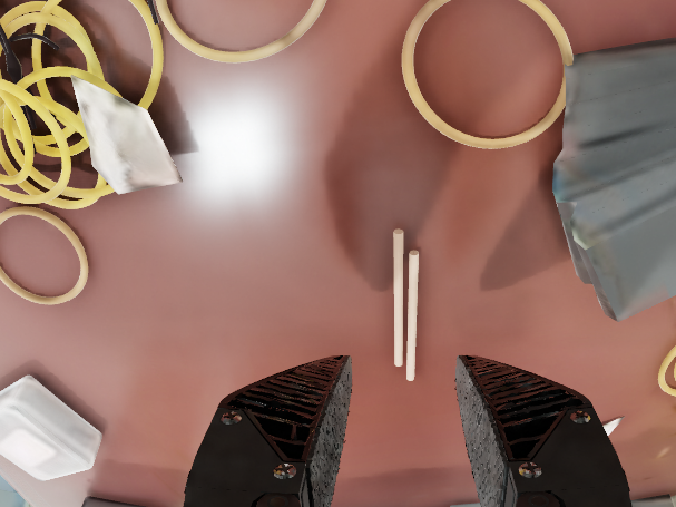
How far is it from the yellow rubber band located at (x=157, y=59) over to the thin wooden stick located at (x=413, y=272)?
10.3 cm.
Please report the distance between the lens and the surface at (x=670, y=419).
22.7 cm.
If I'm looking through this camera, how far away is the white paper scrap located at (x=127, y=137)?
15.1 cm.
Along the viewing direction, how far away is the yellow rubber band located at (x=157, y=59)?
14.7 cm.
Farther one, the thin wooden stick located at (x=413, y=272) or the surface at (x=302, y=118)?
The thin wooden stick located at (x=413, y=272).
